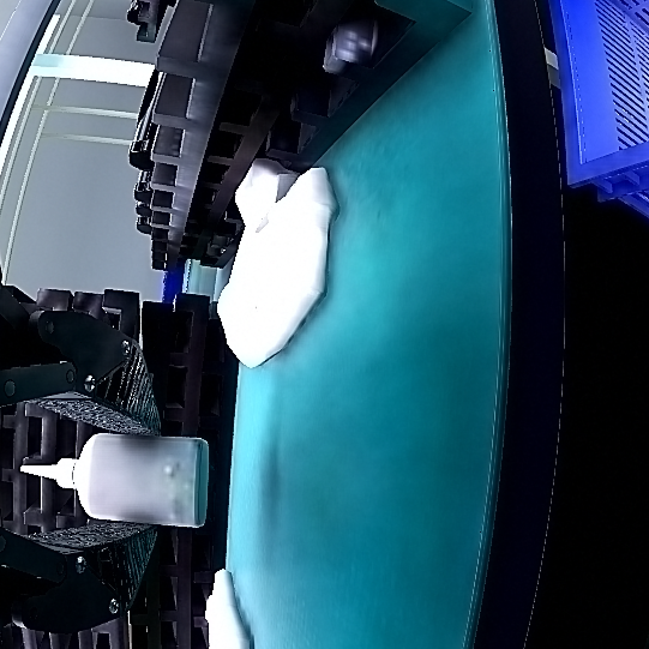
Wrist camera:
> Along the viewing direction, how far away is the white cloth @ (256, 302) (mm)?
192 mm.
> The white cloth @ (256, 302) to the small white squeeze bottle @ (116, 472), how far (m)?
0.088 m.
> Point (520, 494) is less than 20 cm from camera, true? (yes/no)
Yes.
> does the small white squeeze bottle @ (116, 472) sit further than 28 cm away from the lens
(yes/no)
No.
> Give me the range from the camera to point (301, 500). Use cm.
15.2 cm.
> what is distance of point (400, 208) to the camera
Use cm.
11.6 cm.
